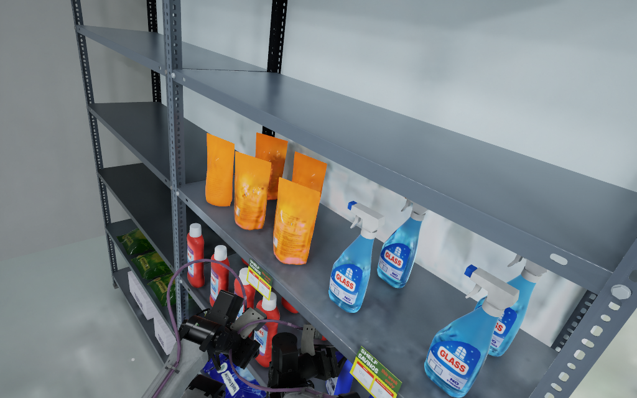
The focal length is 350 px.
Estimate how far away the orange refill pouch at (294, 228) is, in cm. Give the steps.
Real size: about 21.3 cm
Opposite edges: (291, 264), (299, 184)
Size in the image = sqrt((299 - 291)^2 + (264 - 184)^2) = 80 px
Depth = focal length * real size / size in the image = 350 * 21.3 / 80 = 93.2 cm
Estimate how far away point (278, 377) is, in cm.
74.2
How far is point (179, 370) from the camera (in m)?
0.63
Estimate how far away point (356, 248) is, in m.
0.72
